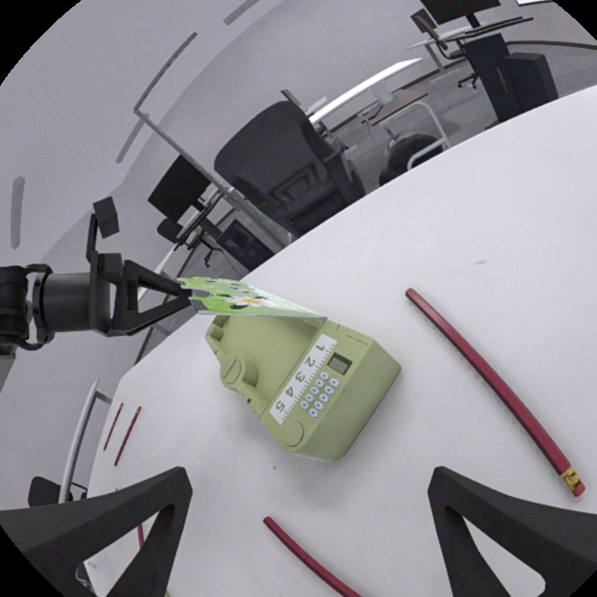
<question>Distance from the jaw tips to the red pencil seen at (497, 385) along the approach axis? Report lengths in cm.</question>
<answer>~5 cm</answer>
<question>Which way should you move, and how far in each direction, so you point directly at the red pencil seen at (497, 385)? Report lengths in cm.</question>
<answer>right 11 cm and up 1 cm</answer>
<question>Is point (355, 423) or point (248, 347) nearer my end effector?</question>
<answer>point (355, 423)</answer>
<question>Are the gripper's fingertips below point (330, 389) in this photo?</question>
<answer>yes</answer>
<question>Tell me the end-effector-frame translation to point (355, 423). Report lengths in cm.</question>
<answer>right 3 cm, down 3 cm and forward 8 cm</answer>
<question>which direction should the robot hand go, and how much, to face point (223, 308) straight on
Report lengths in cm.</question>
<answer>left 5 cm and up 5 cm</answer>
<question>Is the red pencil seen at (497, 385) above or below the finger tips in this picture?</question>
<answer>above</answer>
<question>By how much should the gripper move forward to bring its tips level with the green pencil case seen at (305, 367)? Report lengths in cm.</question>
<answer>~10 cm</answer>
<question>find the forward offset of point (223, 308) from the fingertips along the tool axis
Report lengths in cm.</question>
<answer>~9 cm</answer>
